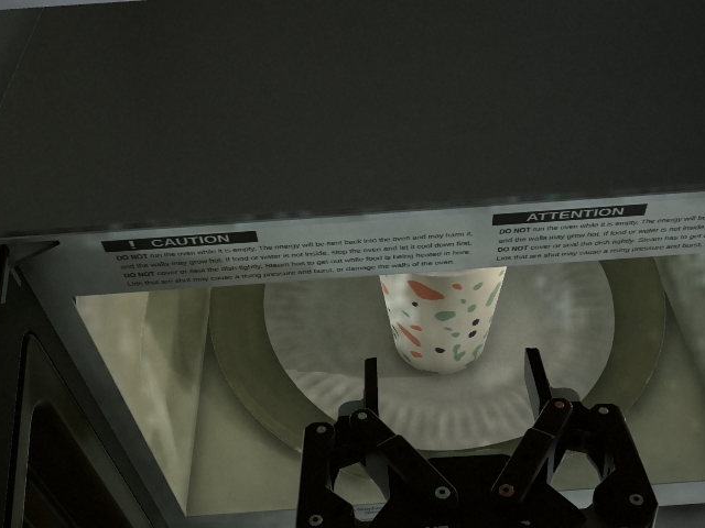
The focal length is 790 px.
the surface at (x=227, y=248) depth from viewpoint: 28 cm.
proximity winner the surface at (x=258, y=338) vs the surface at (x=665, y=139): The surface at (x=665, y=139).
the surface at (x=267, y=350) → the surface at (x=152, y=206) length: 24 cm.
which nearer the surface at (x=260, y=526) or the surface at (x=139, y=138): The surface at (x=139, y=138).
